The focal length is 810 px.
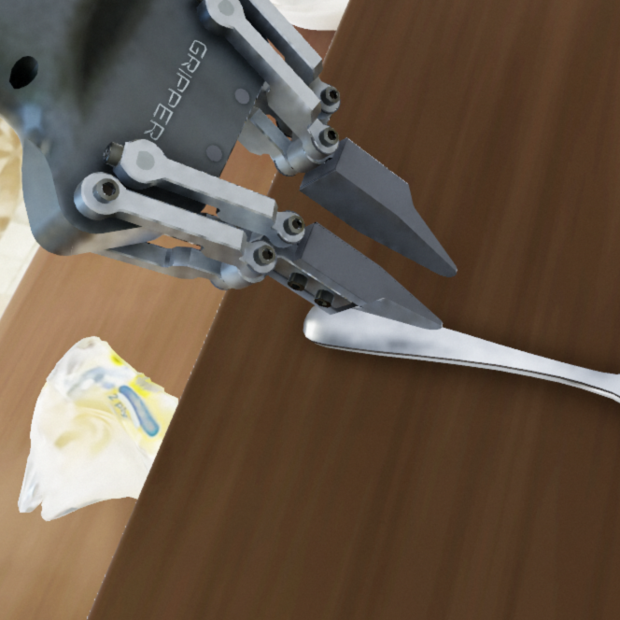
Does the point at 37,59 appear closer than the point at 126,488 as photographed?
Yes

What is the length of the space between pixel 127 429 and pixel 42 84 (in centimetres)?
40.4

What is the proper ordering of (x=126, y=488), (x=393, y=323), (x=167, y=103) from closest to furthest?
(x=167, y=103), (x=393, y=323), (x=126, y=488)

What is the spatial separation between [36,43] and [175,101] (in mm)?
36

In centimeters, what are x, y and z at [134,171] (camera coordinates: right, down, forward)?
(-4.1, -3.3, 19.3)

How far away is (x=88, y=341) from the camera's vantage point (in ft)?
1.835

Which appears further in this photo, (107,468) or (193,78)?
(107,468)

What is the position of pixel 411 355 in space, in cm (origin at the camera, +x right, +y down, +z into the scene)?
(3.7, 1.6, 29.7)

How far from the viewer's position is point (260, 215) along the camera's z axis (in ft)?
0.691

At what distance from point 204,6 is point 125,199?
0.061 metres

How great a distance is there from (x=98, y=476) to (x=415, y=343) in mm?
348

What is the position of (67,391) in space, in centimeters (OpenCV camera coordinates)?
(-15.9, 5.3, 56.3)

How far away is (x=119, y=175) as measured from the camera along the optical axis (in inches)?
7.69

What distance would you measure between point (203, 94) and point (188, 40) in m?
0.015

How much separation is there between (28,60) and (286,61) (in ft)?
0.237

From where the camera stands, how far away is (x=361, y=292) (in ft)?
0.769

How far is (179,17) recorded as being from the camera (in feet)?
0.703

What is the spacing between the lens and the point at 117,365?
0.565 metres

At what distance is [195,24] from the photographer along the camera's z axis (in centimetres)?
21.6

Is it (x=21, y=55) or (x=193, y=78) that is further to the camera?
(x=193, y=78)

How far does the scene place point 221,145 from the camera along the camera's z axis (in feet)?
0.704

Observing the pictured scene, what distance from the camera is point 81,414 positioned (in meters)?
0.588

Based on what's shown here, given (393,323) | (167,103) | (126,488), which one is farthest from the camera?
(126,488)
